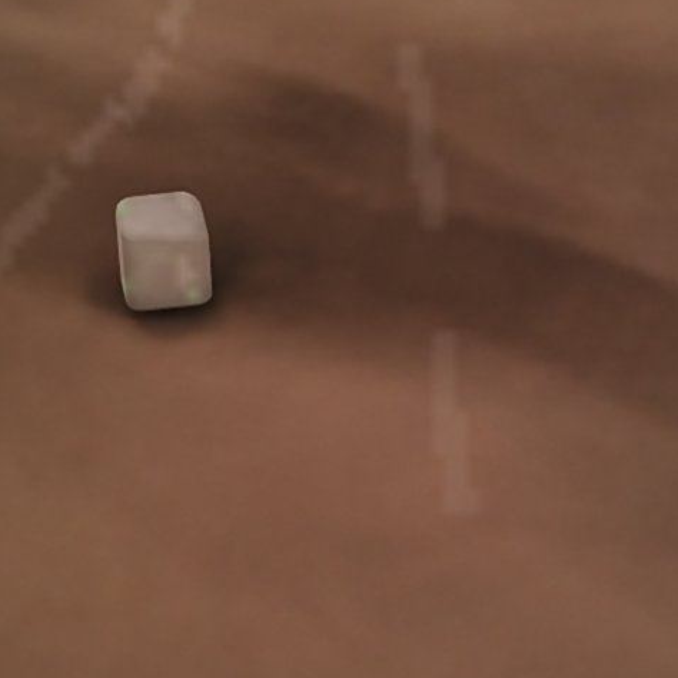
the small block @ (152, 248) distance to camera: 0.877 m
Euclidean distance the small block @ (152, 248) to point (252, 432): 0.076 m
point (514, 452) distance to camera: 0.816 m
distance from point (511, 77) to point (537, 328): 0.171 m
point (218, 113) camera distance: 1.007 m
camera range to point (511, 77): 1.023 m
